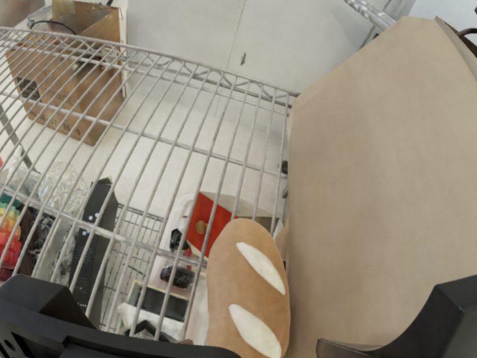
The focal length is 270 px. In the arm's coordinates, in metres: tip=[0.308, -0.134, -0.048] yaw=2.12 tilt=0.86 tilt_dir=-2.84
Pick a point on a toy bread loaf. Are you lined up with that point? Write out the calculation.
Toy bread loaf: at (242, 297)
Spot straight below the gripper: (246, 345)
Gap right in the picture ≈ -0.003 m
Gap up in the picture ≈ 0.033 m
Picture right, in the arm's axes = (cos(yaw), sin(yaw)) = (cos(2.12), sin(2.12)) = (-0.522, 0.853)
Picture up, in the arm's axes = (-sin(yaw), cos(yaw)) = (-0.853, -0.522)
Move = gap right · picture right + gap up · picture up = -0.003 · (-0.522, 0.853) + 0.033 · (-0.853, -0.522) = (-0.027, -0.020) m
Goal = tip + move = (0.308, -0.134) + (-0.027, -0.020) = (0.281, -0.154) m
Length of the move = √((-0.027)² + (-0.020)²) = 0.034 m
Lined up (within 0.02 m)? 0.034 ≥ 0.02, so no
